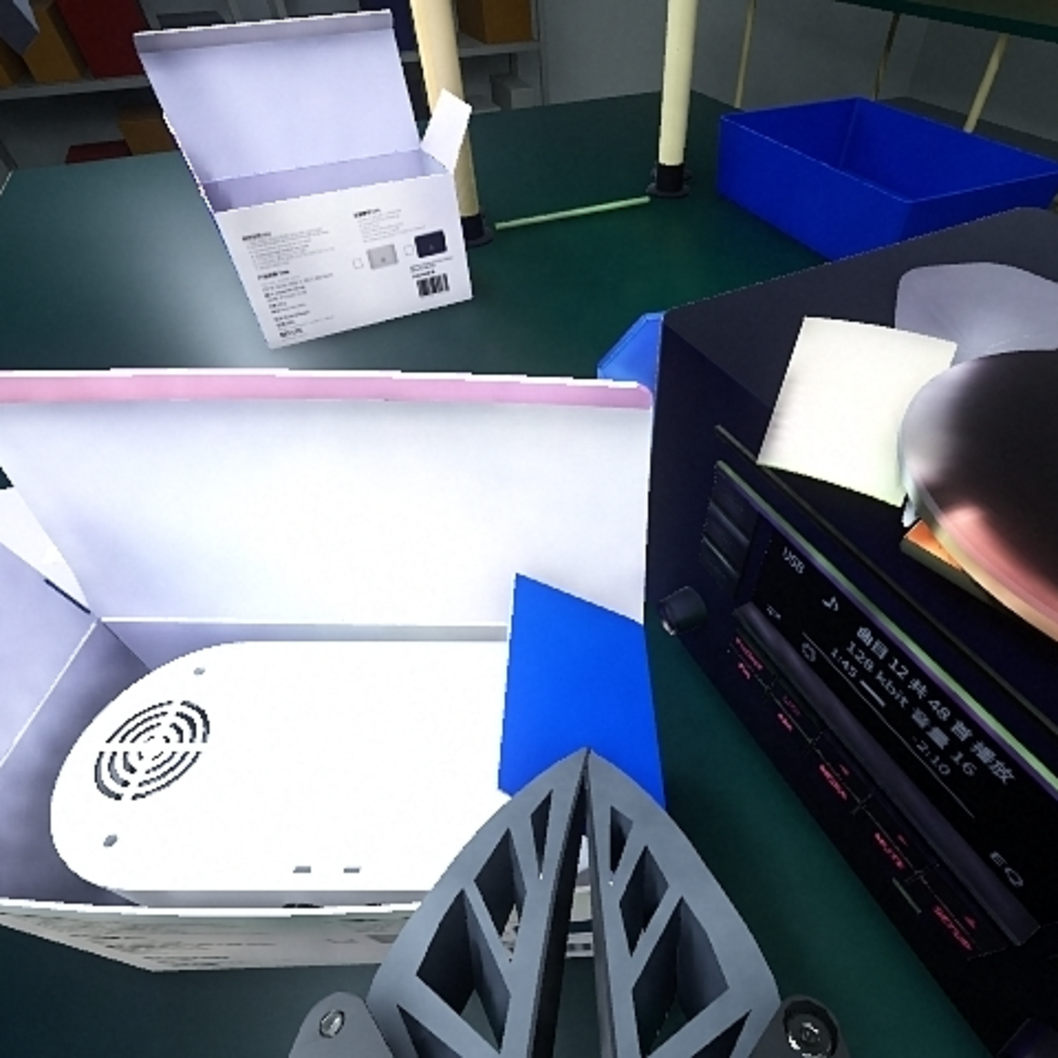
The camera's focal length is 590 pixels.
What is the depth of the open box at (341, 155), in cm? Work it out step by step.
Actual size ≈ 20.6 cm
Endpoints: (200, 192), (466, 124)
Size in the image = √((466 - 200)² + (192 - 124)²) = 275 px
Depth = focal length · actual size / size in the image = 590 · 20.6 / 275 = 44.2 cm
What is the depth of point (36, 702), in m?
0.163
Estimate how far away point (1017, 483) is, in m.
0.130
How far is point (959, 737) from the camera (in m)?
0.149
